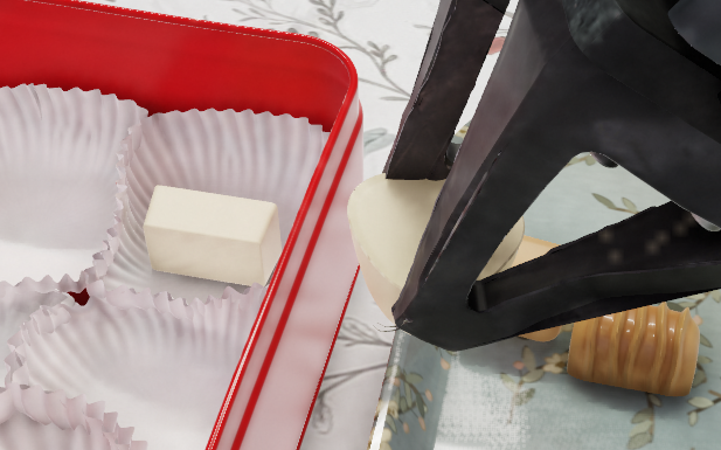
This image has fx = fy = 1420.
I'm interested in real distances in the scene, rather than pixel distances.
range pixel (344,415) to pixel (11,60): 15 cm
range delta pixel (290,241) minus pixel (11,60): -9 cm
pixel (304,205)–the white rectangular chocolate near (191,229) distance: 6 cm
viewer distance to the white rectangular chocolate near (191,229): 37 cm
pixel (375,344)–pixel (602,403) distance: 6 cm
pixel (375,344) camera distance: 38 cm
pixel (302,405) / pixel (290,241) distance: 5 cm
